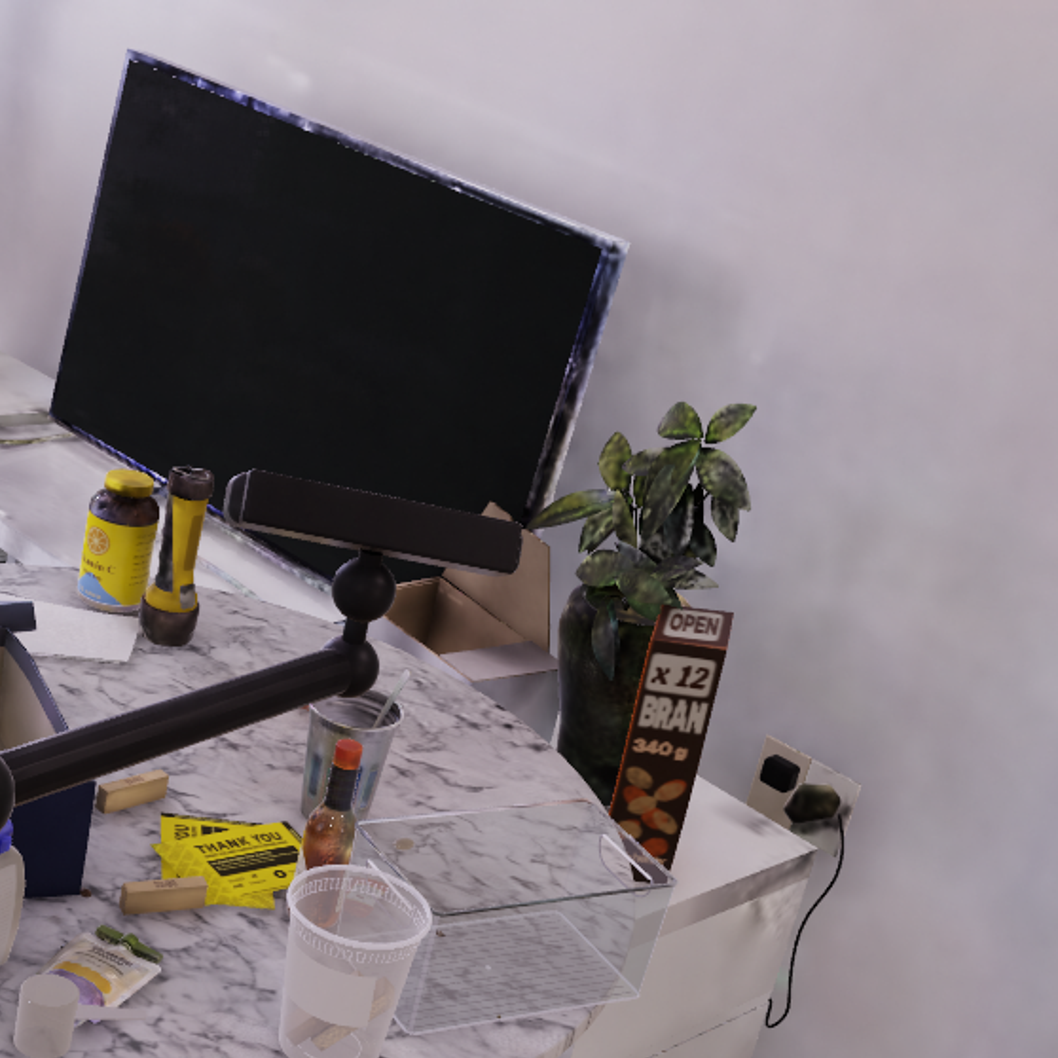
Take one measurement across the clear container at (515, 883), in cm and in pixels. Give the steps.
Physical size ≈ 19.3 cm
Endpoints: (502, 806), (537, 1014)
Size in pixels = √((537 - 502)² + (1014 - 806)²) = 211 px
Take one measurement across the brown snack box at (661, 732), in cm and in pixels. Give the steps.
Physical size ≈ 9.0 cm
Endpoints: (629, 724), (705, 743)
Size in pixels = √((705 - 629)² + (743 - 724)²) = 78 px
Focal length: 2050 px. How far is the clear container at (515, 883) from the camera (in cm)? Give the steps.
Distance from the camera = focal length × physical size / size in pixels = 2050 × 19.3 / 211 = 187.5 cm
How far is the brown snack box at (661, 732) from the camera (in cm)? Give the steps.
Distance from the camera = focal length × physical size / size in pixels = 2050 × 9.0 / 78 = 236.5 cm
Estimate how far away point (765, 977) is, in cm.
252.8
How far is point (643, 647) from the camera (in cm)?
233.6
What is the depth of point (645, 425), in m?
2.75
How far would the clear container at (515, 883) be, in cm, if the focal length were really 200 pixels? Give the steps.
Distance from the camera = focal length × physical size / size in pixels = 200 × 19.3 / 211 = 18.3 cm
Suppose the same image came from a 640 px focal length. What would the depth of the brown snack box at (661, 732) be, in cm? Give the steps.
Distance from the camera = focal length × physical size / size in pixels = 640 × 9.0 / 78 = 73.8 cm
